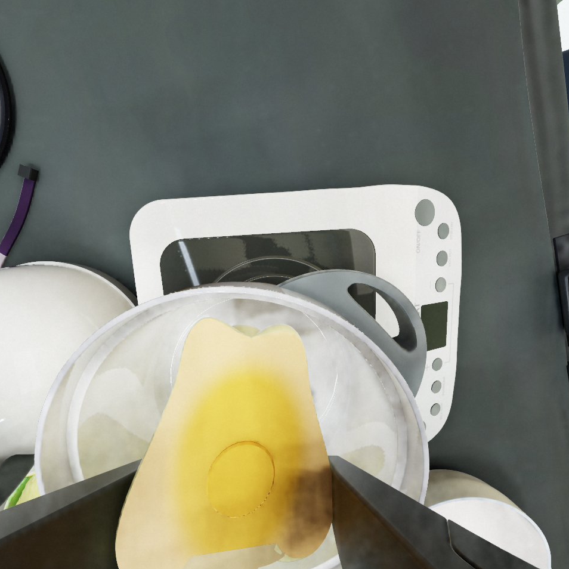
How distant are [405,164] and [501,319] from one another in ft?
0.42

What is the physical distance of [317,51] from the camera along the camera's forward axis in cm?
13.3

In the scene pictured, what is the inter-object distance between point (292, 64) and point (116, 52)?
10.7cm

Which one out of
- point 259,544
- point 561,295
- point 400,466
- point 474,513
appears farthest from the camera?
point 474,513

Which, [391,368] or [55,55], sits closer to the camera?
[391,368]

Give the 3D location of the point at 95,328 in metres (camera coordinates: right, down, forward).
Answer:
(-0.101, 0.024, 0.113)

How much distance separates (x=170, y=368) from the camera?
0.12m

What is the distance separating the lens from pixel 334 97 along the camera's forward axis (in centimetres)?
13.7

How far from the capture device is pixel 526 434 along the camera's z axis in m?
0.17

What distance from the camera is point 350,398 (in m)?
0.12

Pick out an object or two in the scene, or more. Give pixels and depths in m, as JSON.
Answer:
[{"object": "long thin curved strip", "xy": [25, 204], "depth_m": 0.137}]

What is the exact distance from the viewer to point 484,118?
0.463 ft

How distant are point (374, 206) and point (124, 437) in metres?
0.16

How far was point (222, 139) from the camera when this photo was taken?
13.8 centimetres

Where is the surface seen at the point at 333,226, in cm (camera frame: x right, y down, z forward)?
(2.5, -3.0, 11.3)

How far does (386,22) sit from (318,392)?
0.724ft

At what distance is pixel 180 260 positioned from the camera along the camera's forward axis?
0.11m

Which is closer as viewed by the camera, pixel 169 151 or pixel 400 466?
pixel 400 466
